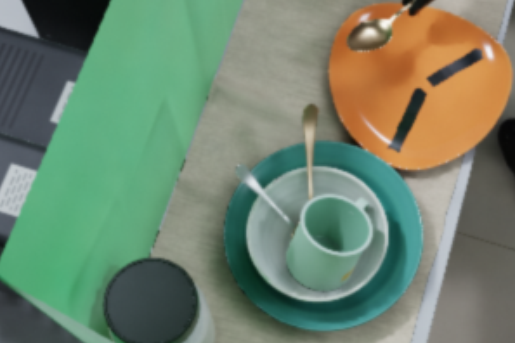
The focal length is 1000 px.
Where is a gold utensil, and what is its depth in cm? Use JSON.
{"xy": [311, 123], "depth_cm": 120.4}
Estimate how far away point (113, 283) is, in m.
1.068
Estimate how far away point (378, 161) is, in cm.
126.3
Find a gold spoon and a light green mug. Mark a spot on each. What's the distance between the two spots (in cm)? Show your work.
Gold spoon: at (378, 28), depth ≈ 128.2 cm
Light green mug: at (351, 231), depth ≈ 120.1 cm
Difference in the image plane ≈ 26.4 cm
Depth difference = 128.2 - 120.1 = 8.1 cm
Distance = sqrt(difference in the image plane^2 + depth difference^2) = sqrt(26.4^2 + 8.1^2) = 27.6 cm
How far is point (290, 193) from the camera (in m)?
1.233
